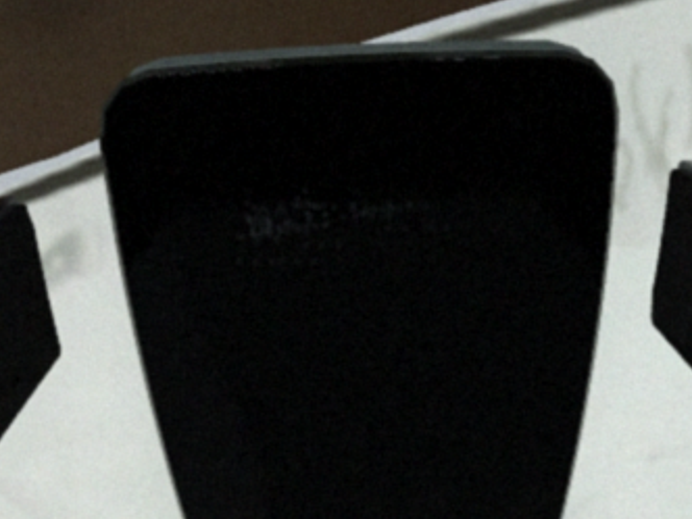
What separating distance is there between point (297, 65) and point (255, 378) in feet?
0.158

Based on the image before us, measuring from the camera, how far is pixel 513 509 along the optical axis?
0.350 feet

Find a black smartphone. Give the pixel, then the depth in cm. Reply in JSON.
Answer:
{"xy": [286, 276], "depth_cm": 8.7}

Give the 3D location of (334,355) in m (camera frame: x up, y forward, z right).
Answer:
(-0.015, 0.092, -0.002)

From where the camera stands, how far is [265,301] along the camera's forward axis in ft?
0.291

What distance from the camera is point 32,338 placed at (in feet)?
0.245

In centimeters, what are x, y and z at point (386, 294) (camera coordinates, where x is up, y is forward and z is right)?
(-0.5, 8.8, 0.6)

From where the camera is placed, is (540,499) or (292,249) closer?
(292,249)

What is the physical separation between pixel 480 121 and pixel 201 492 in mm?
80

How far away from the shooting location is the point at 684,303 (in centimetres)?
7.2

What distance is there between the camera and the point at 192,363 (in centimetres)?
9.3

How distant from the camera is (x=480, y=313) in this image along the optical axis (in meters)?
0.090

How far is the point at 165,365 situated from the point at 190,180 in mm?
31

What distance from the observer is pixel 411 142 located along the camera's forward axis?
8.0cm

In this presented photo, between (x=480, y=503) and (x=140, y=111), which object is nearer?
(x=140, y=111)

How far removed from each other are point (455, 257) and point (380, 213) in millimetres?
13

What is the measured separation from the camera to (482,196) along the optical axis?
8.3cm
